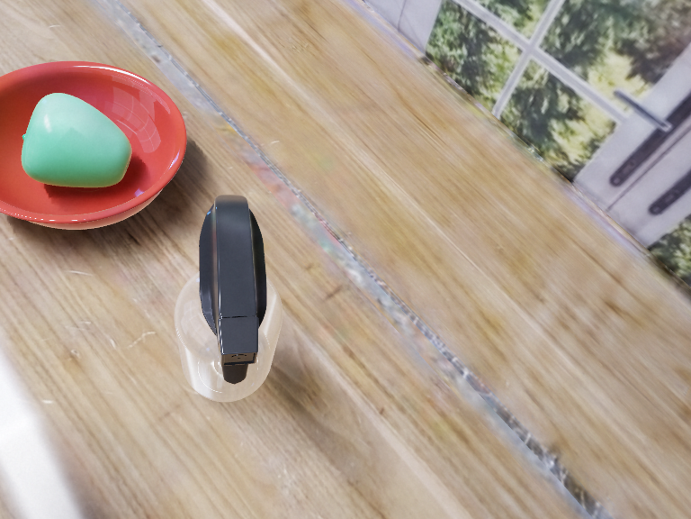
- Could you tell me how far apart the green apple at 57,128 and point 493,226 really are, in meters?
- I get 0.383 meters.
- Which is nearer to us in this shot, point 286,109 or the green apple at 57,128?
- The green apple at 57,128 sits closer.
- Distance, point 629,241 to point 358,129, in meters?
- Roughly 0.309 meters.
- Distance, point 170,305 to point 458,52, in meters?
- They're about 0.424 meters apart.
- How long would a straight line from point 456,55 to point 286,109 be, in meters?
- I'd say 0.215 meters.
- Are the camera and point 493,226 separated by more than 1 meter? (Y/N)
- N
